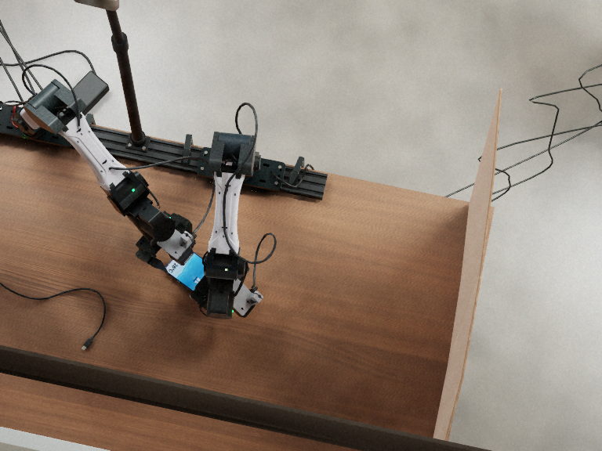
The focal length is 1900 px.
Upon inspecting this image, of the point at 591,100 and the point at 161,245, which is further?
the point at 591,100

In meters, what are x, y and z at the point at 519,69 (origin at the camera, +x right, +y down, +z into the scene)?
(0.610, -0.437, 5.305)

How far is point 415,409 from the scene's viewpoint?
427.1 cm

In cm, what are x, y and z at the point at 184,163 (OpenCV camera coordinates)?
(-27.1, -14.5, 441.5)

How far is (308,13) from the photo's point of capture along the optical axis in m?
5.357

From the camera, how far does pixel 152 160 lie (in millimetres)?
4428

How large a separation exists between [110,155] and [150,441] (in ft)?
2.173

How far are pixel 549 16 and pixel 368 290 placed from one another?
53.41 inches

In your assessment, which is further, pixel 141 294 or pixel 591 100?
pixel 591 100

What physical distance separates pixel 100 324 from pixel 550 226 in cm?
142.9

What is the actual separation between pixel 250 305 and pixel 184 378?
240 mm

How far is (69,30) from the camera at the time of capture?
534.3cm

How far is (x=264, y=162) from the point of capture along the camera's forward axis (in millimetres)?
4414

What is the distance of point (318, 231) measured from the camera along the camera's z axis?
439.6 cm

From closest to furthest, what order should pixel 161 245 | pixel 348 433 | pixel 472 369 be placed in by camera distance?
pixel 348 433, pixel 161 245, pixel 472 369

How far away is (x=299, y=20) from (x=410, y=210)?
1115mm

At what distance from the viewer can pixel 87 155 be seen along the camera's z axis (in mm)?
4052

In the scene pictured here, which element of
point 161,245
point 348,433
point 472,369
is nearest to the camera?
point 348,433

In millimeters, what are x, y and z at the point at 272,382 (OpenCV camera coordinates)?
(-65, 355, 4290)

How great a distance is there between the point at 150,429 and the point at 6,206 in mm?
631

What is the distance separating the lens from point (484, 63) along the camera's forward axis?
17.422ft

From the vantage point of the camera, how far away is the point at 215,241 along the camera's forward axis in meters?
4.011
